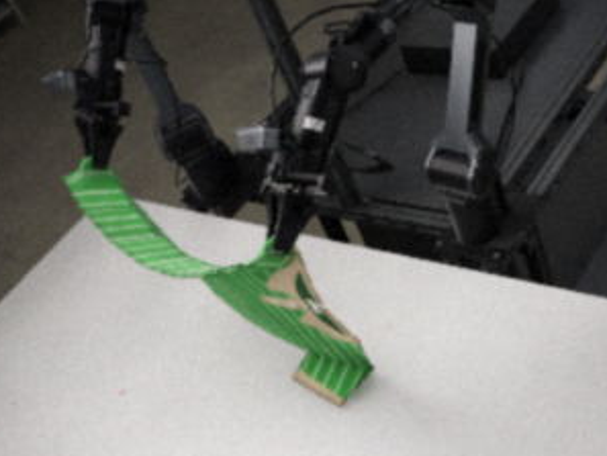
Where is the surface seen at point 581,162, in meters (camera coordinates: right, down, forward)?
(0.580, -0.137, 1.956)

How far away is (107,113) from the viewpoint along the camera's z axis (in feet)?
4.82

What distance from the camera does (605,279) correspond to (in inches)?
79.49

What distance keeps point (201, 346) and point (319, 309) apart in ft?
1.25

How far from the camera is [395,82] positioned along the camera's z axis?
1982 mm

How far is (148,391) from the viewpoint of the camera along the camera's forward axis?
5.048 feet

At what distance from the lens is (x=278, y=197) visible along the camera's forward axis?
1.15m

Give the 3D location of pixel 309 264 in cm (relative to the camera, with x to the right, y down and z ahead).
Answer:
(1.1, 6.4, 162.6)

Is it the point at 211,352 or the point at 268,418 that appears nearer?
the point at 268,418

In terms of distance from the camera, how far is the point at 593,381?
1.22 m

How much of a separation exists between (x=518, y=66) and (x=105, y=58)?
2.678 feet

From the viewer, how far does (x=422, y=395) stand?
4.307 ft

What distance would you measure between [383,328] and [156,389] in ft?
1.27

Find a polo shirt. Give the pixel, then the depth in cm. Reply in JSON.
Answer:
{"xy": [268, 287], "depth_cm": 126.7}

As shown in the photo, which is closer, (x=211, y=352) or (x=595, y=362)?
(x=595, y=362)

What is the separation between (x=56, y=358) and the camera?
169.6 centimetres

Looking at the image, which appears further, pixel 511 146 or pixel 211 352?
pixel 511 146

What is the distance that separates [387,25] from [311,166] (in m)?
0.21
